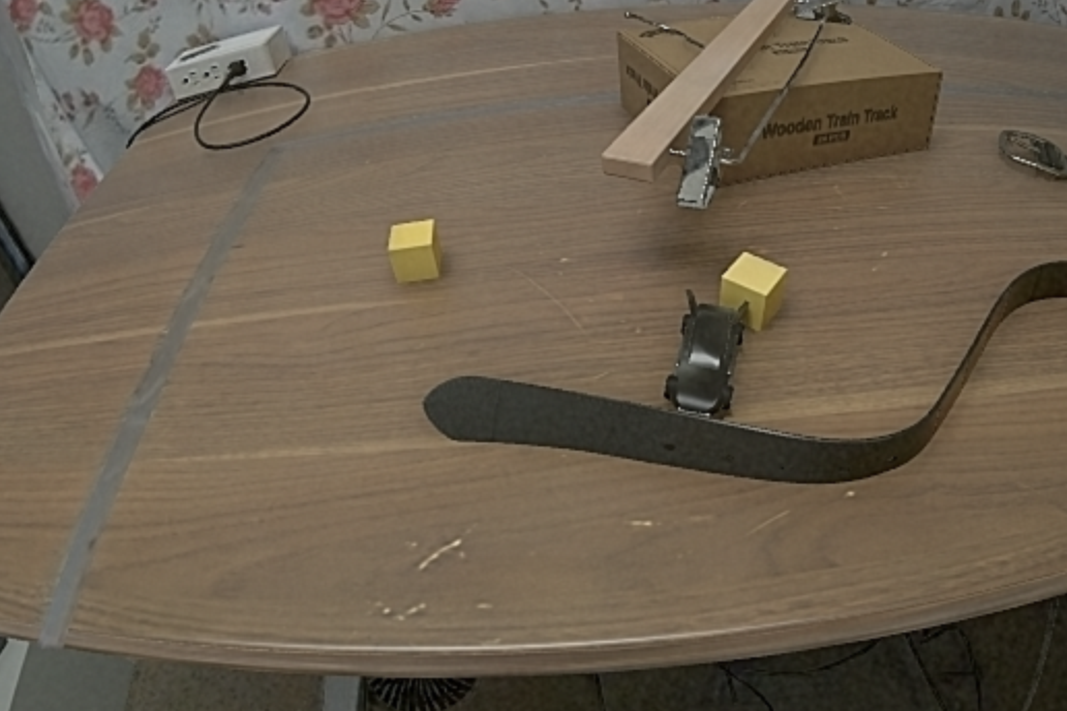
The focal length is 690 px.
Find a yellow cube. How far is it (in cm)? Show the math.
Location: (412, 259)
Endpoints: (411, 223), (419, 280)
Apparent size = √((419 - 411)² + (280 - 223)²) = 58 px
Physical size ≈ 3.5 cm
Depth = focal length × physical size / apparent size = 690 × 3.5 / 58 = 41.6 cm
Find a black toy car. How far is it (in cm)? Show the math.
Location: (699, 362)
Endpoints: (678, 350), (736, 360)
Apparent size = √((736 - 678)² + (360 - 350)²) = 59 px
Physical size ≈ 2.8 cm
Depth = focal length × physical size / apparent size = 690 × 2.8 / 59 = 32.7 cm
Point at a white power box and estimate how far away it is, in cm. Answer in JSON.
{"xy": [207, 63], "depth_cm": 70.6}
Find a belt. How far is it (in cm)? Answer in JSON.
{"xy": [542, 406], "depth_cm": 30.6}
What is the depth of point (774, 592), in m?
0.240
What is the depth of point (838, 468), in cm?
26.2
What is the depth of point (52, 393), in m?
0.390
